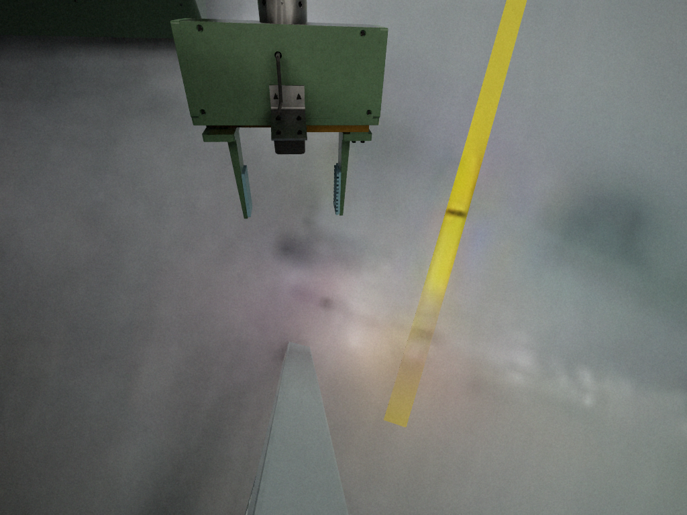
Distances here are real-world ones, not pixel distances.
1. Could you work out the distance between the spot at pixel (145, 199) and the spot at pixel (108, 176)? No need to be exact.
About 8 cm.
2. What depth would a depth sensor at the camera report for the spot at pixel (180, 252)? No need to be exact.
About 65 cm.
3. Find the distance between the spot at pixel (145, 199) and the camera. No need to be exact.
About 65 cm.
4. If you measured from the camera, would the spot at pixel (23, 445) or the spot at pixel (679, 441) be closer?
The spot at pixel (23, 445).
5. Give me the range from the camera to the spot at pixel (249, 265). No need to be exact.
About 66 cm.
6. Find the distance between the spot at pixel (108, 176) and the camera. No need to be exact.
About 64 cm.
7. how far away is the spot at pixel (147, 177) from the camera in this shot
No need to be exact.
About 65 cm.
